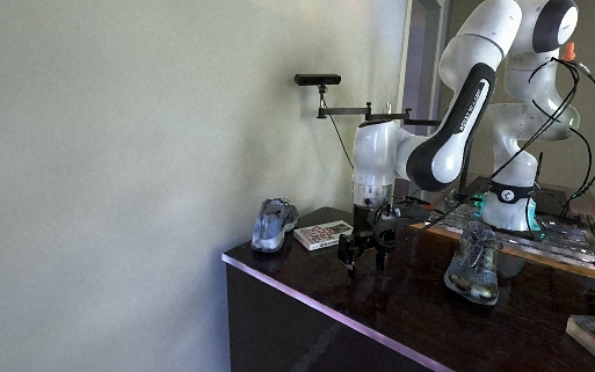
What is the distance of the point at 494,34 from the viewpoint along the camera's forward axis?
0.489 meters

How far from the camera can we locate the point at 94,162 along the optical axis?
0.554 meters

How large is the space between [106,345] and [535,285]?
0.950 m

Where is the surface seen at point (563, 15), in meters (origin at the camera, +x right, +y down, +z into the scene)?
(0.517, -0.332, 0.479)

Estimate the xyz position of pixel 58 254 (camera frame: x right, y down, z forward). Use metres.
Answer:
(-0.419, 0.119, 0.543)

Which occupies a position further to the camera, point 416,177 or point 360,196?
point 360,196

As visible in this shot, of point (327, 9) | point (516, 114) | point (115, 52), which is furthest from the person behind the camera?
point (327, 9)

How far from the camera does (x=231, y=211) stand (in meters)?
0.830

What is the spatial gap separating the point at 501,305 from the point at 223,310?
0.726m

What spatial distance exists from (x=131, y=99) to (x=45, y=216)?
251mm

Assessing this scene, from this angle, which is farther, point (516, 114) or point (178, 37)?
point (516, 114)

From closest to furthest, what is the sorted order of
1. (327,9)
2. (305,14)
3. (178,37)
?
(178,37), (305,14), (327,9)

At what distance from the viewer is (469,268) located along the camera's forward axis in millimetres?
575

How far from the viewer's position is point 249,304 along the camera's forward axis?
73.0 cm

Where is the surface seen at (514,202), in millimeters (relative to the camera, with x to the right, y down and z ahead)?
(665, 49, 798)

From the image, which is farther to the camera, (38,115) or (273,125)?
(273,125)

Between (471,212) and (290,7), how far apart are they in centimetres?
99.7

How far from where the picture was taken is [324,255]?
2.450 feet

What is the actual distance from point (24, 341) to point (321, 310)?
0.511 metres

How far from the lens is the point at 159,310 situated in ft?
2.348

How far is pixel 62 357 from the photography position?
0.581m

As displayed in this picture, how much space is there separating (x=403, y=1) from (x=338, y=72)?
87.1 centimetres

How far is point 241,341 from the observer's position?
31.04 inches
